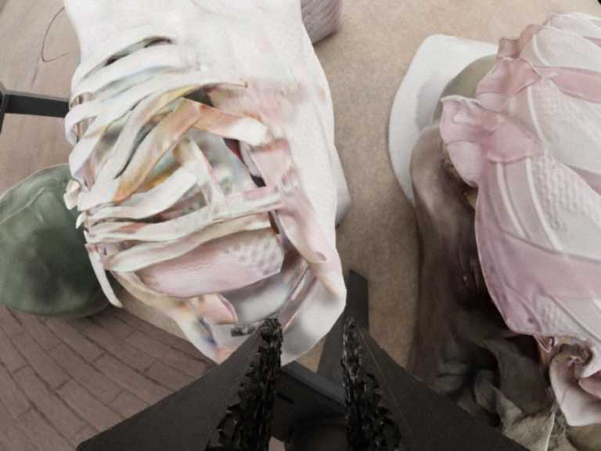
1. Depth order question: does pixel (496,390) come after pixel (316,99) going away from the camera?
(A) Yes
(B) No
A
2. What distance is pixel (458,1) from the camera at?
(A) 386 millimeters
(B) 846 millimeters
A
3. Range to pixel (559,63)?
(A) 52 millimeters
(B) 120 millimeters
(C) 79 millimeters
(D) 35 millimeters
C
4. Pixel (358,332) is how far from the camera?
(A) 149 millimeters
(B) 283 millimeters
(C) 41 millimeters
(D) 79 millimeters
D
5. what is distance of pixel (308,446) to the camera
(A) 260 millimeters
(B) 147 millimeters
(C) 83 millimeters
B
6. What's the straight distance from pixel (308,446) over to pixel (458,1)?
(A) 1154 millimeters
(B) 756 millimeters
B
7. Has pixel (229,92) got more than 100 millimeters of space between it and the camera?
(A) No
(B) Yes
A
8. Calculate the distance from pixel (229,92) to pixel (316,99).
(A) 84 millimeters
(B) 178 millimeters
A
